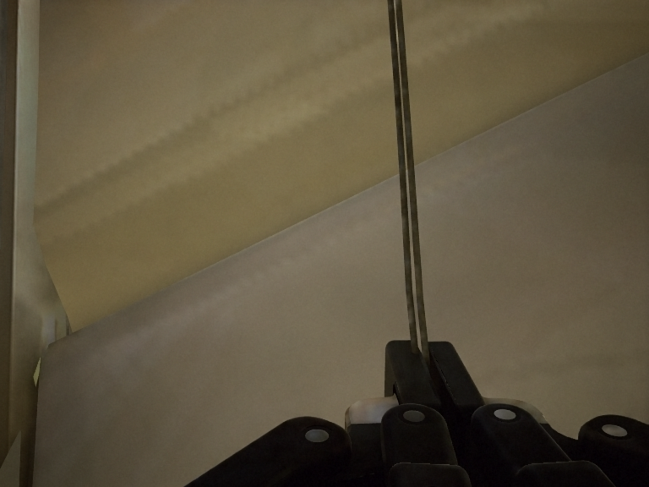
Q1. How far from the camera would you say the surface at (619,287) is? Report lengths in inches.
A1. Its depth is about 10.4 inches.

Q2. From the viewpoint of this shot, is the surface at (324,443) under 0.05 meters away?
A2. No.

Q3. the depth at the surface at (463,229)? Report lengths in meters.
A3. 0.310 meters.

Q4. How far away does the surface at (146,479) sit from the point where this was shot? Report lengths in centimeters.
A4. About 32.6 centimeters from the camera.

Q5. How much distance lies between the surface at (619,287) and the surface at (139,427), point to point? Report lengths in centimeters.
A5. 23.7 centimeters

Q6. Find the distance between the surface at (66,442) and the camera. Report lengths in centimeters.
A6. It's roughly 36.0 centimeters from the lens.

